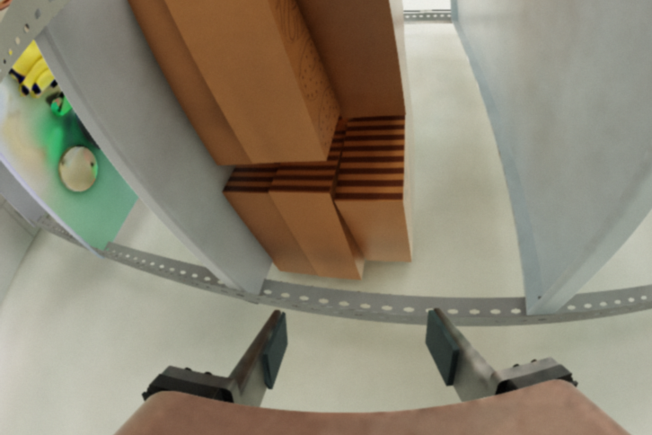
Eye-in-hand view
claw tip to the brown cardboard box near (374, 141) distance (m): 0.184
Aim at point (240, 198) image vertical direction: up
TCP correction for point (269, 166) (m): left: 0.085 / up: 0.094
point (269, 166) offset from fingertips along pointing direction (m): 0.155
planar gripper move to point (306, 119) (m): left: 0.032 / up: 0.122
